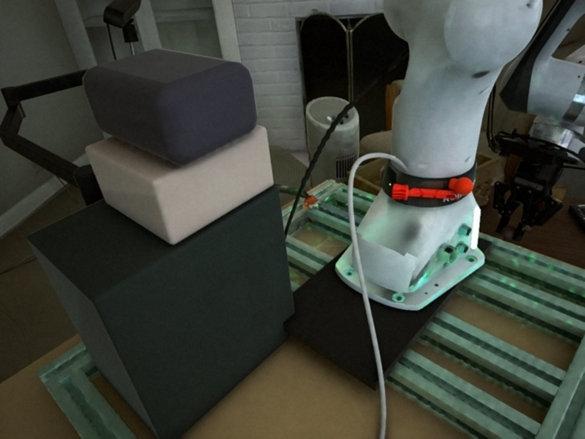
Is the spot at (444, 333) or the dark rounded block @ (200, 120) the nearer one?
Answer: the dark rounded block @ (200, 120)
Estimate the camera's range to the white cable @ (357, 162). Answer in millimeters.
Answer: around 470 millimetres
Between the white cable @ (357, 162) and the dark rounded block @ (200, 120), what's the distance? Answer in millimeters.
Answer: around 184 millimetres
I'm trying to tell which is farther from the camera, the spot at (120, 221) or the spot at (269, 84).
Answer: the spot at (269, 84)
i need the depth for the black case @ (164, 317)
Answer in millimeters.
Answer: around 411 millimetres
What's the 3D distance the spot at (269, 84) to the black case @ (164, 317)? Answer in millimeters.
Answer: around 2293 millimetres
